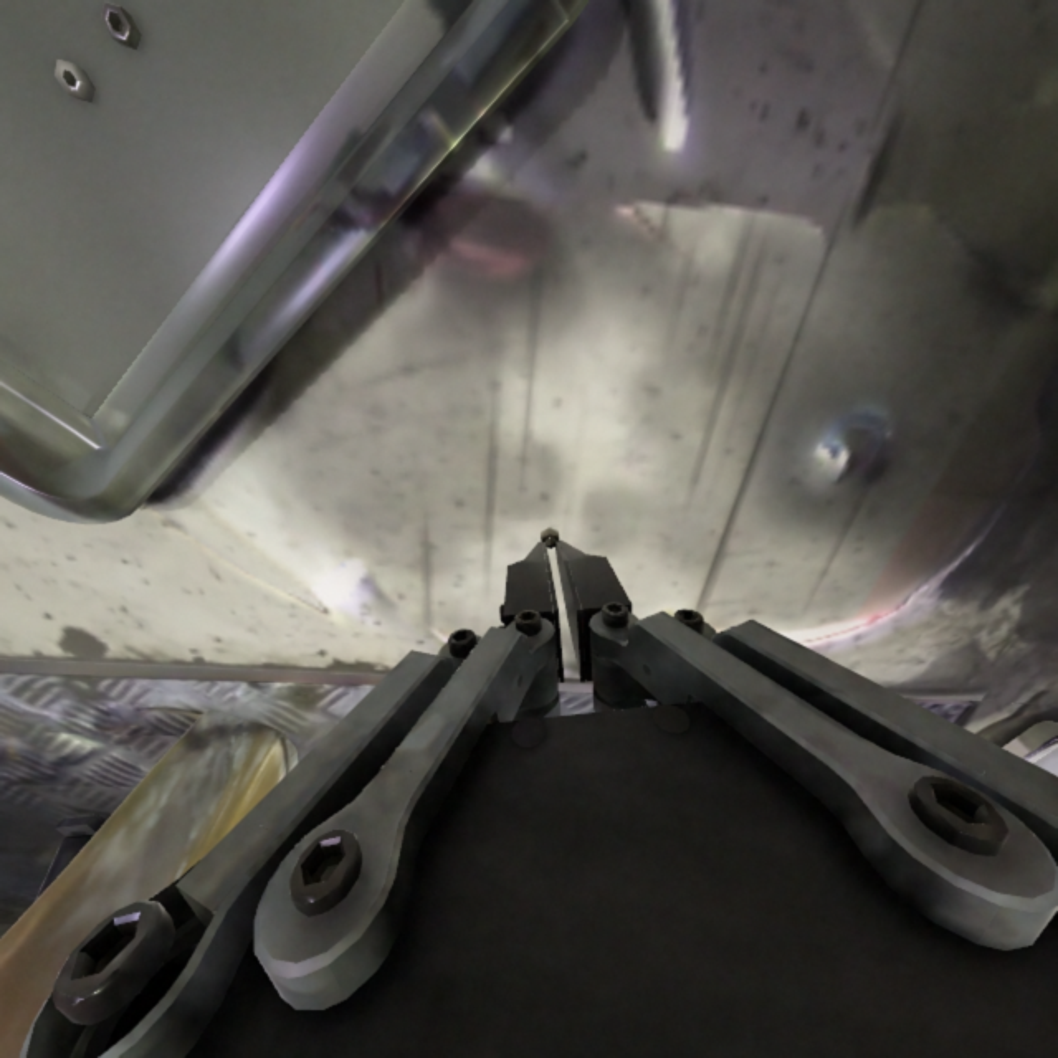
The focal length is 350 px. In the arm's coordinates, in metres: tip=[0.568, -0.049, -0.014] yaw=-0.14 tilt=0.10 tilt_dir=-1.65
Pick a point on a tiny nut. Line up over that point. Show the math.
Tiny nut: at (111, 17)
Going straight down, the gripper lands at: (540, 495)
Error right in the image ~ -0.124 m
Error up in the image ~ 0.176 m
Image right, in the arm's axes = (cos(yaw), sin(yaw)) = (cos(-0.14), sin(-0.14)) = (0.990, -0.140)
Image up, in the arm's axes = (-sin(yaw), cos(yaw)) = (0.140, 0.990)
Move = error right * image right + error up * image up = -0.124 * (0.990, -0.140) + 0.176 * (0.140, 0.990) = (-0.098, 0.192) m
New position = tip + move = (0.568, -0.049) + (-0.098, 0.192) = (0.470, 0.143) m
Distance to move = sqrt((-0.098)**2 + 0.192**2) = 0.216 m
Lined up to begin with (within 0.02 m)? 0.216 >= 0.02, so no
